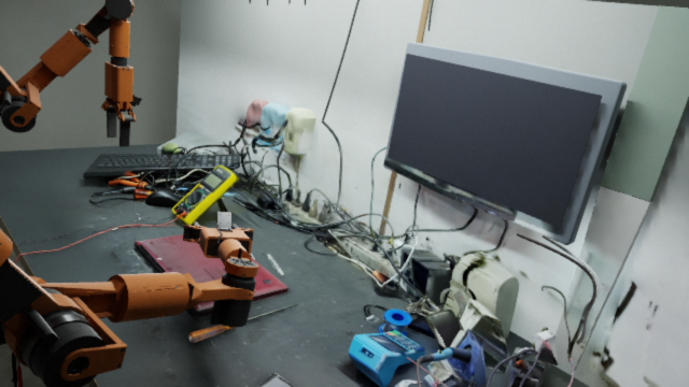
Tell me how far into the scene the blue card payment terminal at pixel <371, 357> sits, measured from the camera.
approx. 874 millimeters
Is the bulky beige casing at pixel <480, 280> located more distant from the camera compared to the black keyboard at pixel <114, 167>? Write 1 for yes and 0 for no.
0
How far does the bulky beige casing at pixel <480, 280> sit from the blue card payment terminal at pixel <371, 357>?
approx. 295 millimeters
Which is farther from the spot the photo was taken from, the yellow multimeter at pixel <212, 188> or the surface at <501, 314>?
the yellow multimeter at pixel <212, 188>
